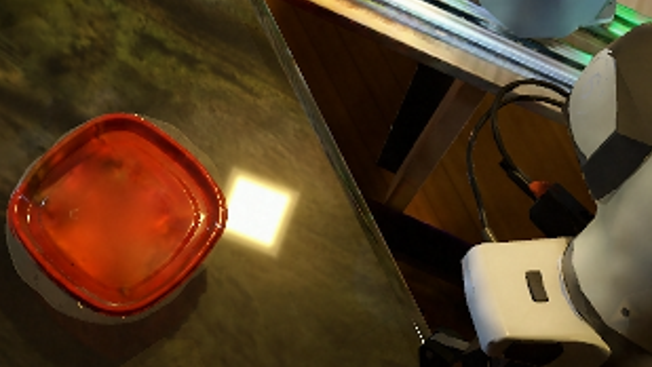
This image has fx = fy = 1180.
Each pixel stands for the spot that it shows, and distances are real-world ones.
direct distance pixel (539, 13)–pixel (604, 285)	0.67 metres
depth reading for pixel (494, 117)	0.76 metres
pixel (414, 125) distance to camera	2.05 metres
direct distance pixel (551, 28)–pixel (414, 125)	0.79 metres
